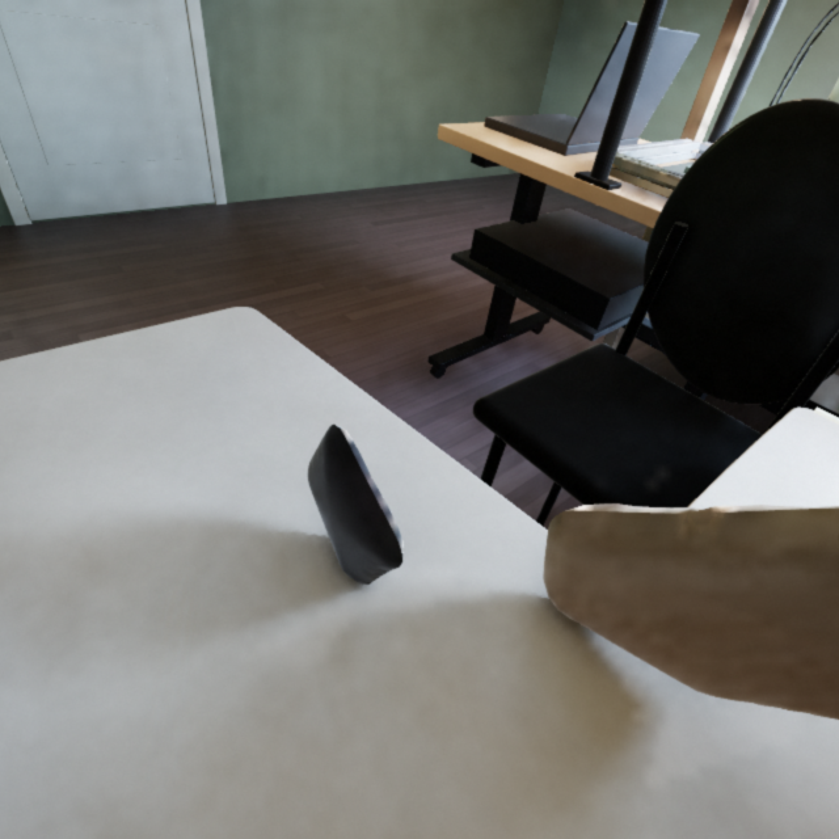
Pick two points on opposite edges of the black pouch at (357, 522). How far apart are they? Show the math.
Actual span: about 9.7 cm
Opposite edges: (318, 444), (383, 573)
Span in the image = sqrt((383 - 318)^2 + (573 - 444)^2) = 144 px
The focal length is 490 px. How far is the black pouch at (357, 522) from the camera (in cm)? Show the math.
Distance = focal length * actual span / span in the image = 490 * 9.7 / 144 = 33.0 cm
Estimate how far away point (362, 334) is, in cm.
186.7
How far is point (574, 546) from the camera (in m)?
0.327
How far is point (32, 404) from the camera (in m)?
0.464
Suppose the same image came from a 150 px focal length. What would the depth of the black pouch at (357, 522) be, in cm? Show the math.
Distance = focal length * actual span / span in the image = 150 * 9.7 / 144 = 10.1 cm
